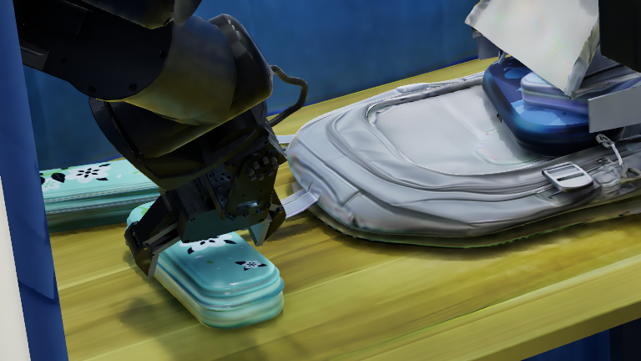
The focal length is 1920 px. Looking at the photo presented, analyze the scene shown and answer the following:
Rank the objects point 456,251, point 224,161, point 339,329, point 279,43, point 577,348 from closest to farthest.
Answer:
1. point 224,161
2. point 339,329
3. point 456,251
4. point 279,43
5. point 577,348

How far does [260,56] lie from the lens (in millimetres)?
1422

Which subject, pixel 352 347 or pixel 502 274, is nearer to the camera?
pixel 352 347

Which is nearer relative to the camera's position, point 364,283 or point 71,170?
point 364,283

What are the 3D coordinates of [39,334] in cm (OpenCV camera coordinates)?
(-16.6, 9.1, 113.7)

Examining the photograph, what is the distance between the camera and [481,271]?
65.97 inches

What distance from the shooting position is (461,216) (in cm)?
170.3

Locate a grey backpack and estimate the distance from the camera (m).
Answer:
[480, 197], 1.729 m

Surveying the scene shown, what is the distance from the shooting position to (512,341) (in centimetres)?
155.0

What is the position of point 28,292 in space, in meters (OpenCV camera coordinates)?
(-0.172, 0.066, 1.135)

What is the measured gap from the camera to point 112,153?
6.566 feet

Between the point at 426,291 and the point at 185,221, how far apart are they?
0.719ft

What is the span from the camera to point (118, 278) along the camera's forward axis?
5.669ft

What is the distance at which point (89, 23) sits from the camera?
127.2 cm

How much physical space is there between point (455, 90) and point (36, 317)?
916 mm

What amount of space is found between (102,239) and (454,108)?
38.4 centimetres

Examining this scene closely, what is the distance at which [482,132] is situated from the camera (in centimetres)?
187.4

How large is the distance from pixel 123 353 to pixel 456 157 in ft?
1.33
